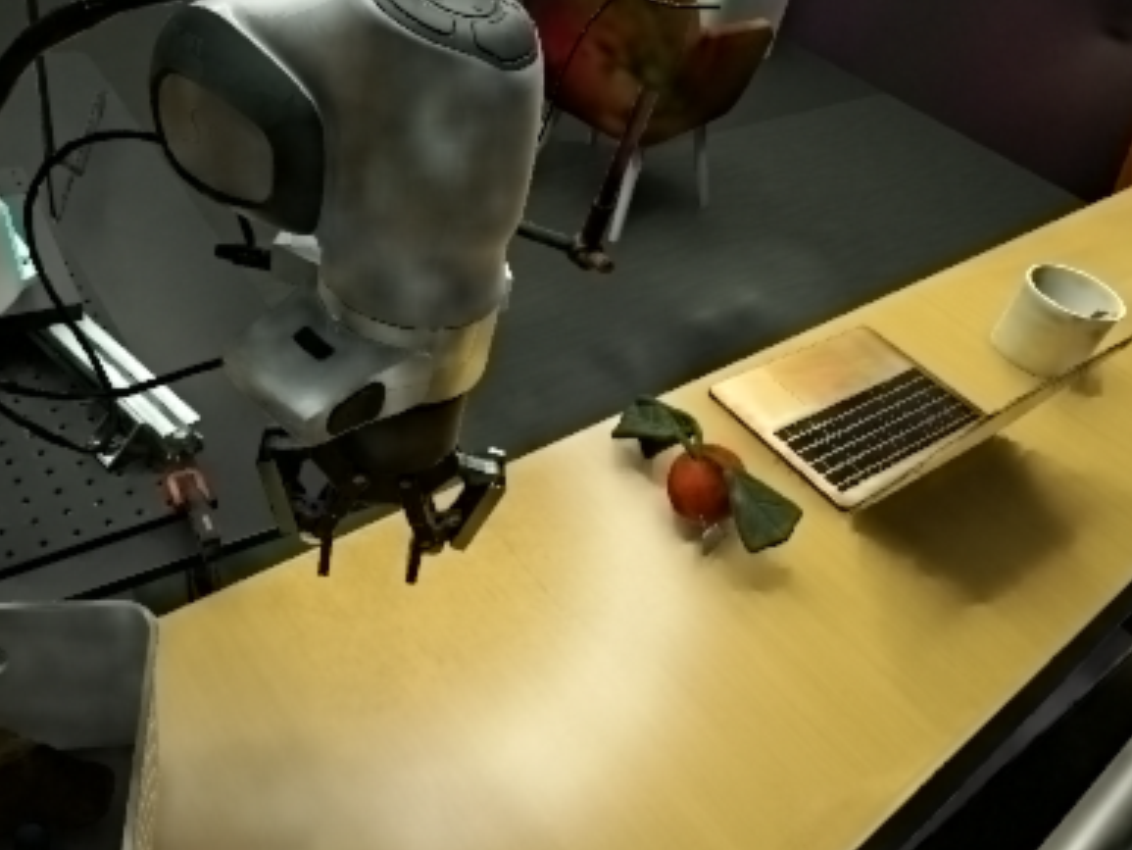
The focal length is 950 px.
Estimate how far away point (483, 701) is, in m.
0.76
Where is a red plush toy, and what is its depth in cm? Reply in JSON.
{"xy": [771, 522], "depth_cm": 88.0}
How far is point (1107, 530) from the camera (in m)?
1.05
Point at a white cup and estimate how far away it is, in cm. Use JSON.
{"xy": [1030, 327], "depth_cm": 122.7}
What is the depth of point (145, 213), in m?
1.15
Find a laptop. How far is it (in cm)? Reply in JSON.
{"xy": [801, 401], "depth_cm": 110.5}
